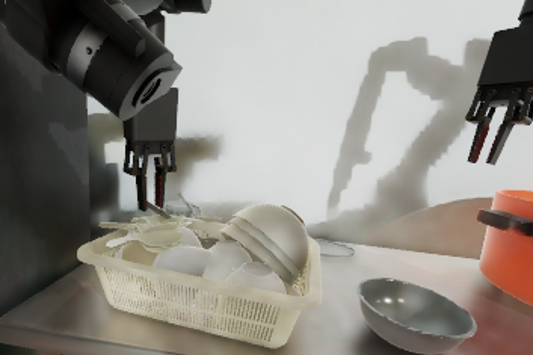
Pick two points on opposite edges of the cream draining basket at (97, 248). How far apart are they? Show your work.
Actual span ≈ 33.8 cm
Opposite edges: (101, 284), (321, 295)
Apparent span = sqrt((321 - 101)^2 + (295 - 284)^2) = 220 px
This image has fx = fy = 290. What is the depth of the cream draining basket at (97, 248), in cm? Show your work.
Depth = focal length * actual span / apparent span = 290 * 33.8 / 220 = 44.6 cm
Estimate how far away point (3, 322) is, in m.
0.431
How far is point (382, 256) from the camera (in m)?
0.846
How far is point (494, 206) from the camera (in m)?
0.690
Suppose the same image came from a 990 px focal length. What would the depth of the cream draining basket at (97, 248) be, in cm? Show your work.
Depth = focal length * actual span / apparent span = 990 * 33.8 / 220 = 152.1 cm
